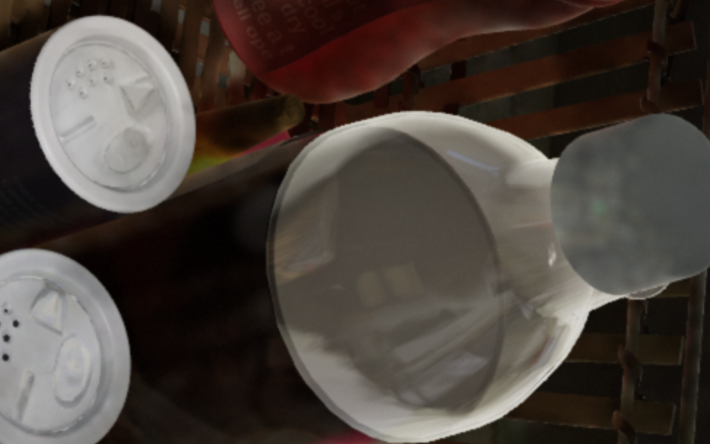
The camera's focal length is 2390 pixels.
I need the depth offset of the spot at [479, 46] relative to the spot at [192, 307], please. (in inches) 6.3 in
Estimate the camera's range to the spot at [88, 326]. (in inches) 18.5 in
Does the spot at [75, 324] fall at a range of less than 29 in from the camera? Yes
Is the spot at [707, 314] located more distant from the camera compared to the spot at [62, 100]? Yes
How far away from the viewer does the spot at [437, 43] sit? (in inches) 23.8 in
